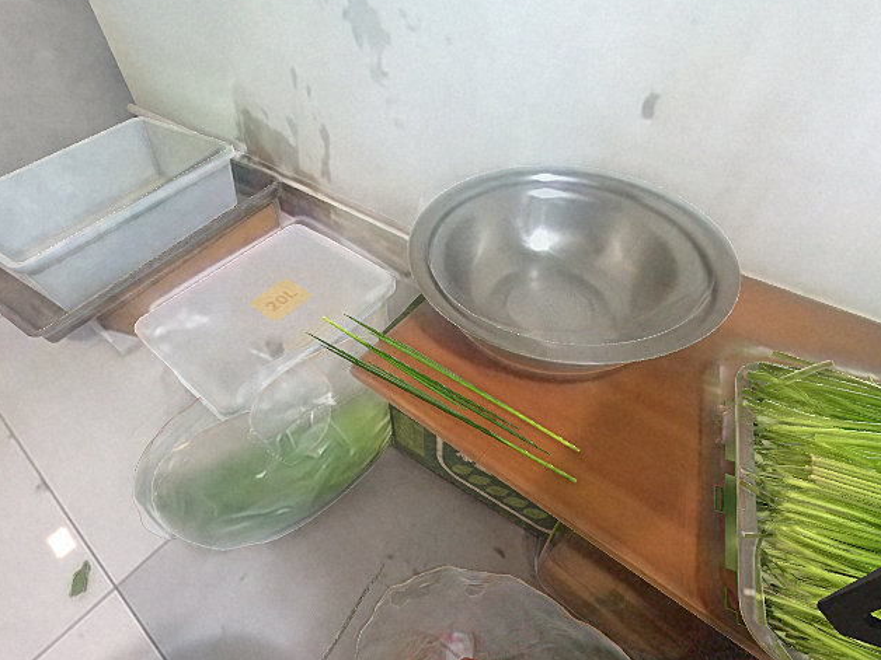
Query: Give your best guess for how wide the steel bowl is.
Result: About 33.2 centimetres
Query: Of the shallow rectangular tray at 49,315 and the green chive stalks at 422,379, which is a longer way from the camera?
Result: The shallow rectangular tray
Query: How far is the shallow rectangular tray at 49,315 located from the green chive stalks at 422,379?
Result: About 80.7 centimetres
